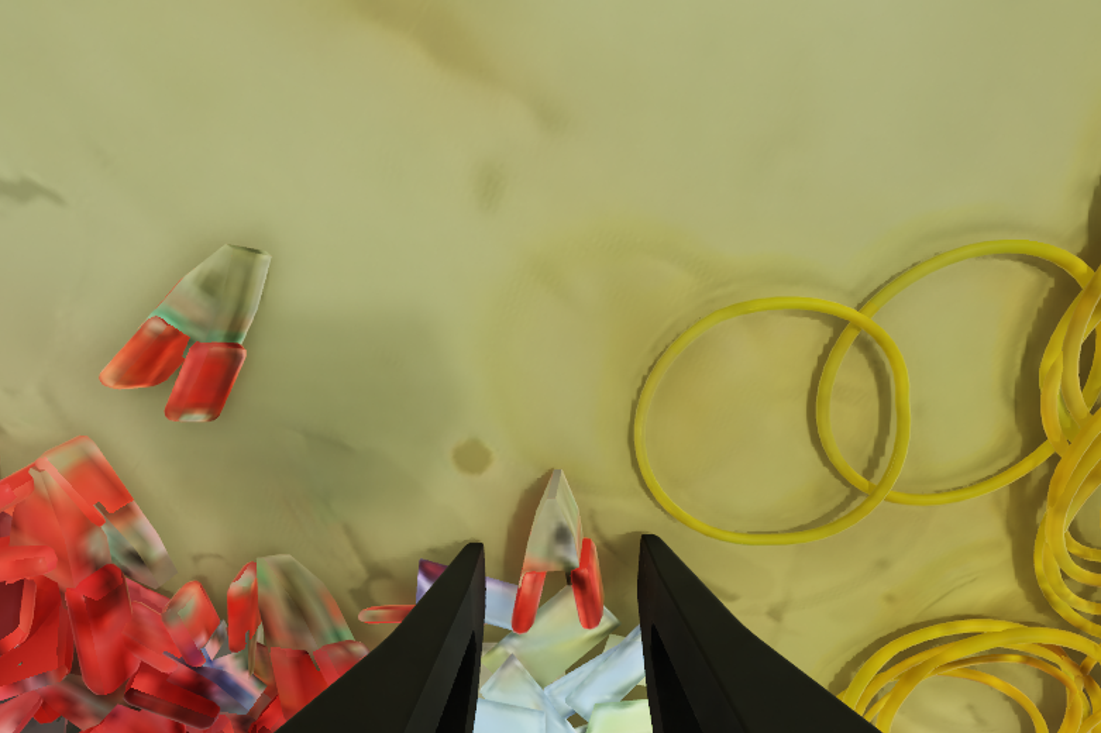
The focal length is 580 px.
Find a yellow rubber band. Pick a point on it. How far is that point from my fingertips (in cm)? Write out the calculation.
Where the fingertips would meet: pixel (561, 568), depth ~ 10.9 cm
Yellow rubber band: pixel (862, 510), depth ~ 9.9 cm
Ahead = object depth - fingertip depth = 9.9 - 10.9 = -1.0 cm
Right of the fingertips ~ 5.1 cm
Down from the fingertips ~ -1.3 cm
Distance = sqrt(ahead**2 + right**2 + down**2) = sqrt((-1.0)**2 + 5.1**2 + (-1.3)**2) = 5.4 cm
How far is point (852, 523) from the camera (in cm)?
10.0
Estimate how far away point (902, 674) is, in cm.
11.5
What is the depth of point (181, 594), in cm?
10.5
